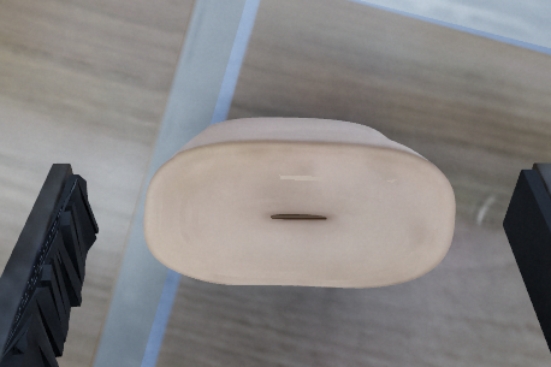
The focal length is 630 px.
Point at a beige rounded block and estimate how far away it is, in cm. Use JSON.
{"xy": [218, 232], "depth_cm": 12.3}
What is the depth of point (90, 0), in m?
0.20
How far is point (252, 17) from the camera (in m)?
0.20
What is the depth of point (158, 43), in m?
0.20
